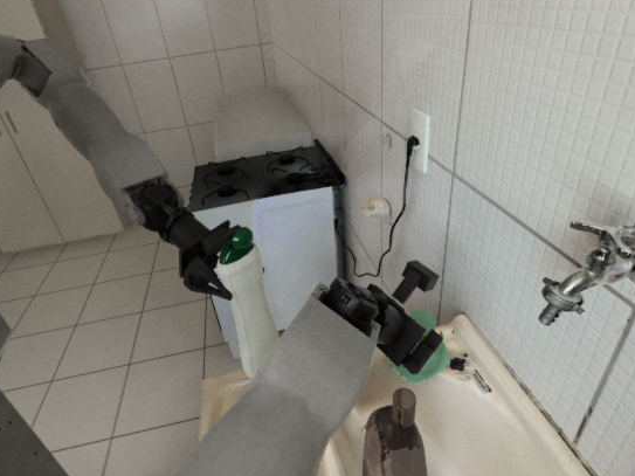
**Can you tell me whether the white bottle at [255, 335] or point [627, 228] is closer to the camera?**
Point [627, 228], it seems.

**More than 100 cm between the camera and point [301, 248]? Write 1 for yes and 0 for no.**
1

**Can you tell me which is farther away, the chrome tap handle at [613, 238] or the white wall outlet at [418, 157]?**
The white wall outlet.

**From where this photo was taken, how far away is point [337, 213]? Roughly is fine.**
Around 159 cm.

